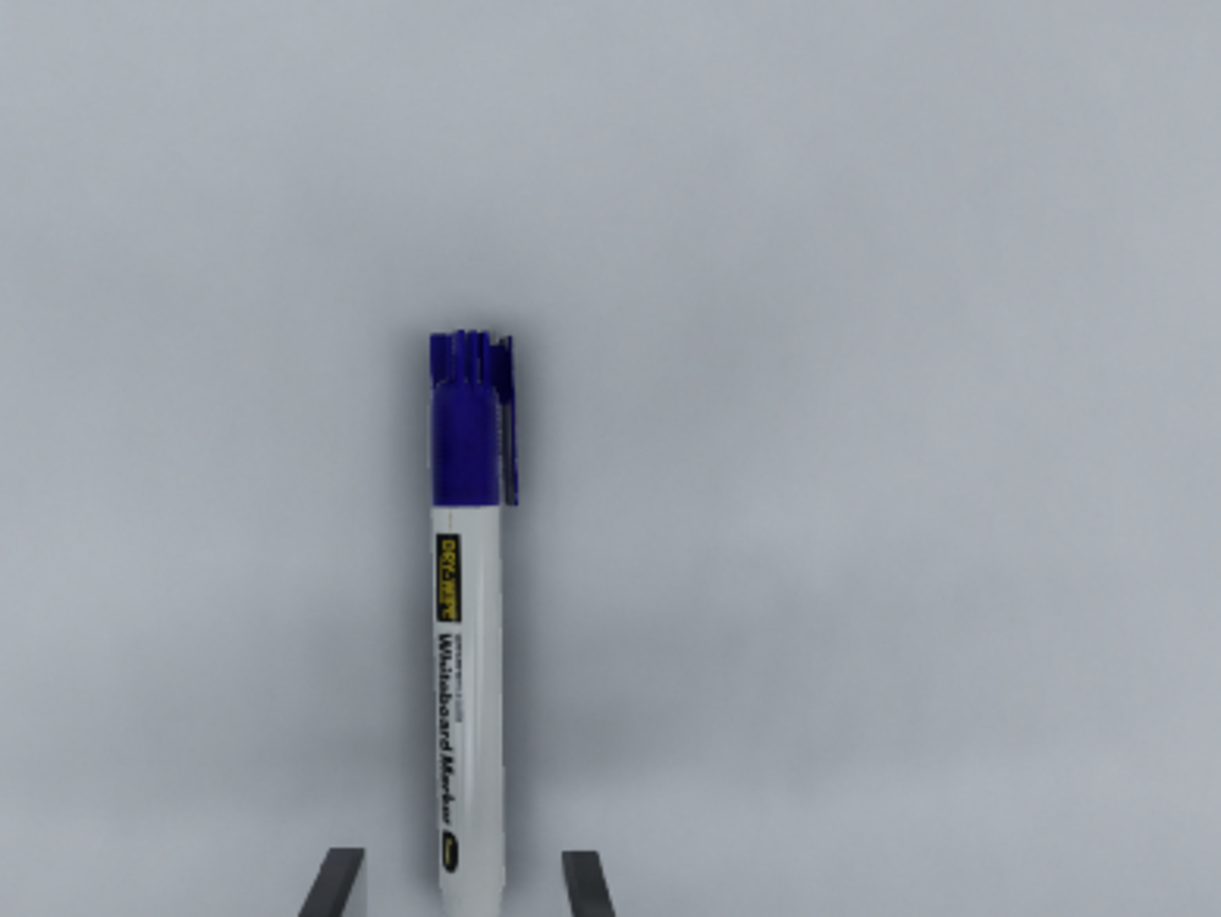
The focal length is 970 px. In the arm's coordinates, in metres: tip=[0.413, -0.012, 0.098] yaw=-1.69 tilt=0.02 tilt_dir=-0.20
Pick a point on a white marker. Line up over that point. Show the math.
White marker: pixel (478, 843)
Where the gripper would land: (466, 840)
Error right in the image ≈ 0.003 m
Error up in the image ≈ -0.001 m
Image right, in the arm's axes = (cos(yaw), sin(yaw)) = (cos(-1.69), sin(-1.69)) = (-0.119, -0.993)
Image up, in the arm's axes = (-sin(yaw), cos(yaw)) = (0.993, -0.119)
Move = error right × image right + error up × image up = 0.003 × (-0.119, -0.993) + (-0.001) × (0.993, -0.119) = (-0.001, -0.003) m
Goal = tip + move = (0.413, -0.012) + (-0.001, -0.003) = (0.412, -0.015) m
Length of the move = √((-0.001)² + (-0.003)²) = 0.003 m
Lined up before the move (within 0.02 m)? 0.003 < 0.02, so yes
